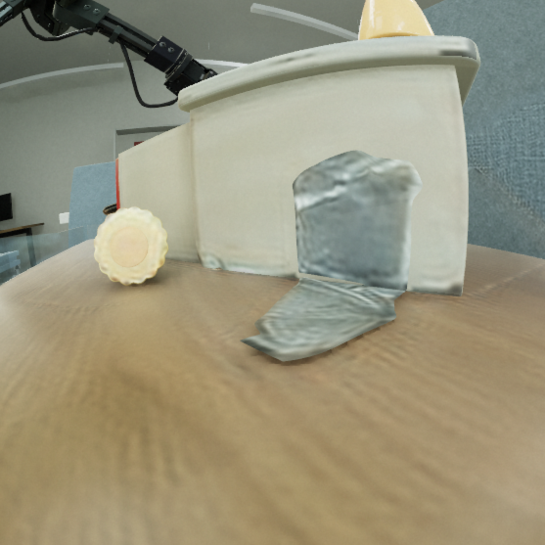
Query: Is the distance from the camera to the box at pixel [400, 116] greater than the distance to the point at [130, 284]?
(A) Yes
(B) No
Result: B
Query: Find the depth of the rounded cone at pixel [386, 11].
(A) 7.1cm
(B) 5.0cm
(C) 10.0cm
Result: A
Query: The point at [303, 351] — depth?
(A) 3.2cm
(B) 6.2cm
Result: B
